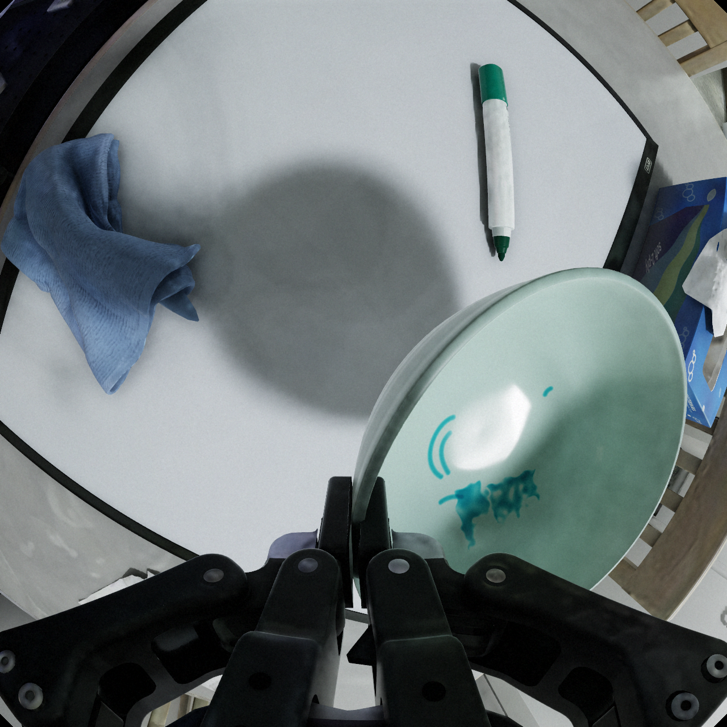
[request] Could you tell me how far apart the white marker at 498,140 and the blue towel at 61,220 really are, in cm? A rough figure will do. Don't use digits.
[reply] twenty-seven centimetres
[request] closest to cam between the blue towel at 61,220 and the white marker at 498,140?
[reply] the blue towel
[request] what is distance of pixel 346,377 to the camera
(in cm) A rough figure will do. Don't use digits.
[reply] twenty-two centimetres
